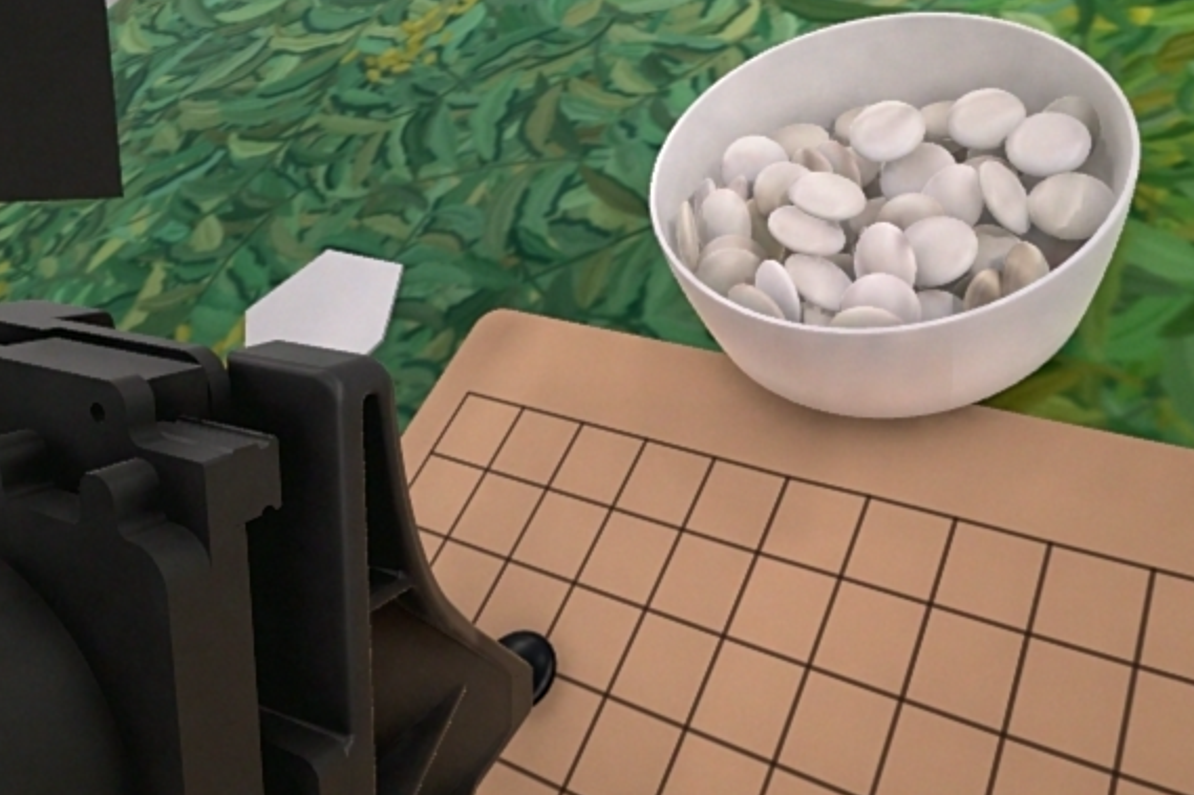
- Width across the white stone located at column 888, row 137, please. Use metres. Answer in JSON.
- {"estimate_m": 0.021}
